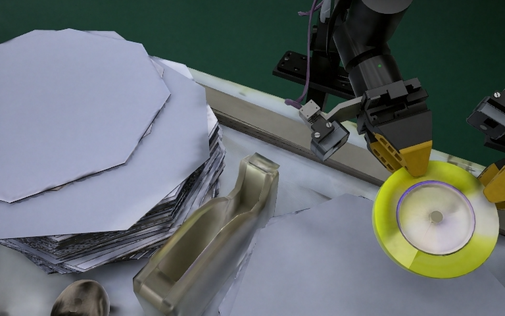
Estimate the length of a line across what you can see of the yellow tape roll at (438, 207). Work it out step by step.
True span ≈ 12.7 cm
Opposite edges: (372, 219), (499, 219)
Span in pixels = 499 − 372 = 127 px
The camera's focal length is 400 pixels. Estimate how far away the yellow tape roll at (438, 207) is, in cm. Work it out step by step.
Depth = focal length × true span / span in pixels = 400 × 12.7 / 127 = 40.0 cm
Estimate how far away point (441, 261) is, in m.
0.406
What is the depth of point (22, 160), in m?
0.542
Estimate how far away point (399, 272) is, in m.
0.534
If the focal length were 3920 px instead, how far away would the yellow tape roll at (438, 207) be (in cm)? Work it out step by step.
Depth = focal length × true span / span in pixels = 3920 × 12.7 / 127 = 392.0 cm
